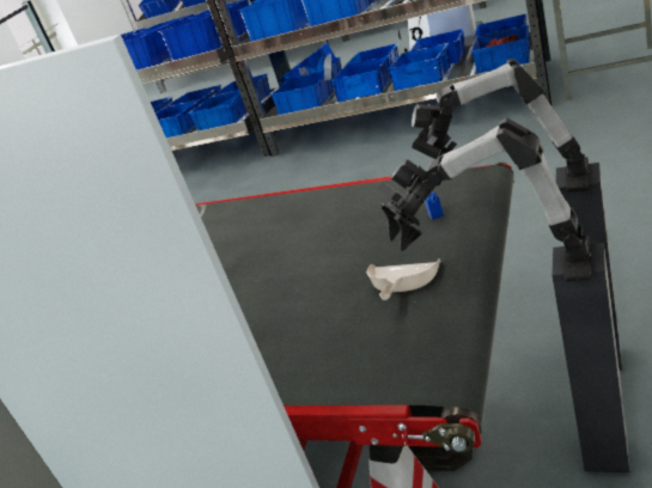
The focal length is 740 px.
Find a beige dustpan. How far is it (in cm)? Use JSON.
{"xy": [400, 280], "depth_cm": 228.8}
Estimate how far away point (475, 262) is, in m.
2.348
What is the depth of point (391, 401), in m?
1.941
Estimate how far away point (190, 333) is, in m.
1.832
